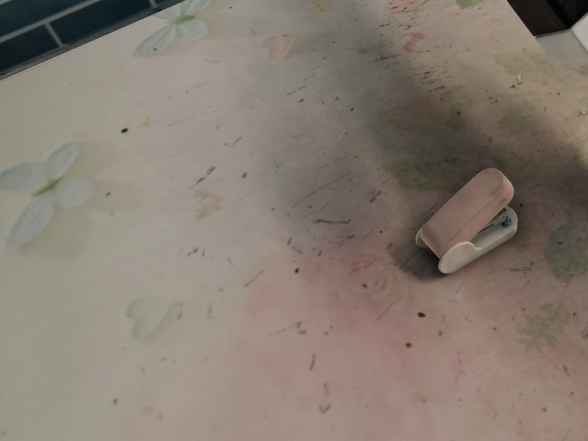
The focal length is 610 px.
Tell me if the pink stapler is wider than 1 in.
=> yes
